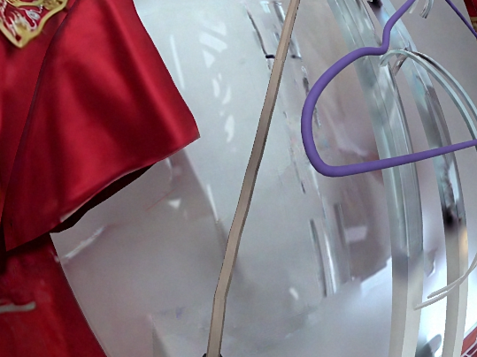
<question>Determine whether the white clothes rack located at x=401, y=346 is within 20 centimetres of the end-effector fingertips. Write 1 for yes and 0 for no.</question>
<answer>0</answer>
